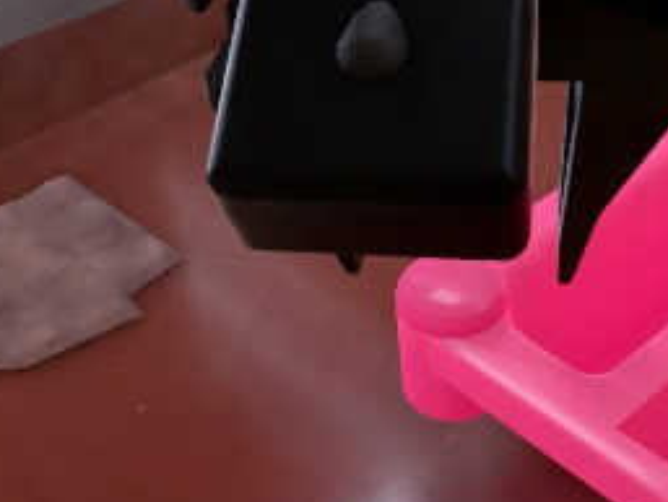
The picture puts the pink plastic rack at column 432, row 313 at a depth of 27.2 cm.
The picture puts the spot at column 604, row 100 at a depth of 20.0 cm.
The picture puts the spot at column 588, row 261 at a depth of 31.5 cm.
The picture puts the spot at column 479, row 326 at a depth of 27.2 cm.
